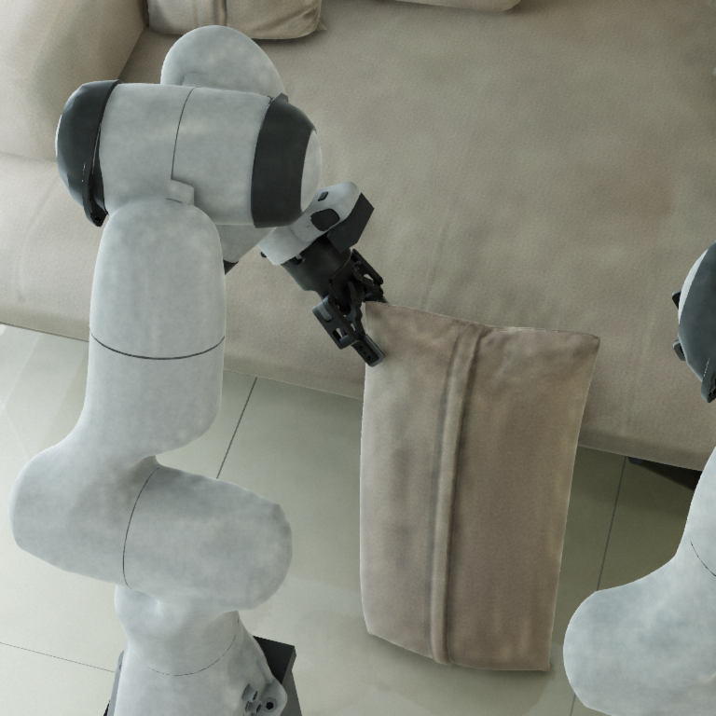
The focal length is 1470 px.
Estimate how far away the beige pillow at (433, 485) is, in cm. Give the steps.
Physical size ~ 26.1 cm
Edges: (360, 475), (568, 506)
Apparent size = sqrt((568 - 360)**2 + (506 - 475)**2) = 210 px
Distance = focal length * physical size / apparent size = 1470 * 26.1 / 210 = 182.7 cm
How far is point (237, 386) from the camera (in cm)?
228.0
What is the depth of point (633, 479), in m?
2.145
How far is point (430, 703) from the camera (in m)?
1.963
